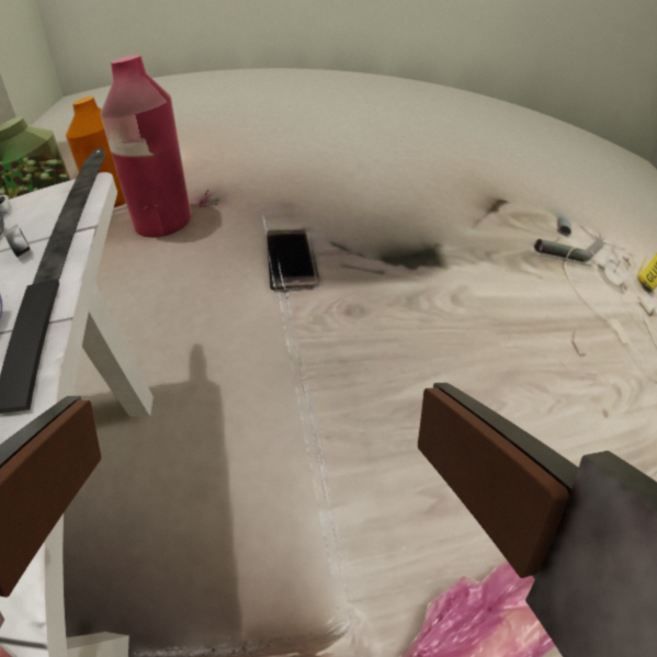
[request] Say the depth of the pink bottle at <148, 149>.
A. 30.9 cm
B. 54.5 cm
[reply] B. 54.5 cm
[request] Determine whether the black saw blade at <35, 317> or point <568, 605> is closer to the camera.
A. the black saw blade at <35, 317>
B. point <568, 605>
[reply] B. point <568, 605>
[request] For this image, is point <521, 510> less than 2.3 cm away from the camera?
A. No
B. Yes
[reply] A. No
[request] I want to know how far the black saw blade at <35, 317> is from the pink bottle at <148, 149>.
A. 203.1 cm
B. 47.0 cm
C. 422.5 cm
D. 97.7 cm
[reply] B. 47.0 cm
